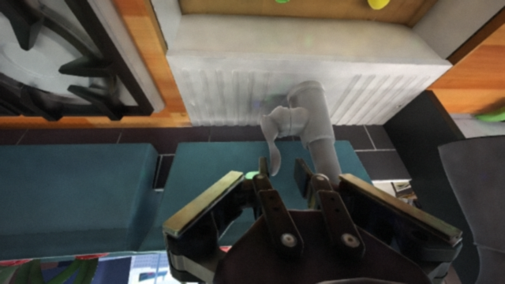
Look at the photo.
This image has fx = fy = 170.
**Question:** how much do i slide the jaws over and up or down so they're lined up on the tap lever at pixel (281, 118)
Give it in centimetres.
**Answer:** 0.4 right and 4.1 up

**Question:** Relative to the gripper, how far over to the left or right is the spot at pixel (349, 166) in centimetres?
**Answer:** 9.5 right

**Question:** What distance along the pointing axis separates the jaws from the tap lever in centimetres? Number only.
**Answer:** 2.9

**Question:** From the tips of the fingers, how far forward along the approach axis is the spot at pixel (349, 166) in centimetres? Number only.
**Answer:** 4.1

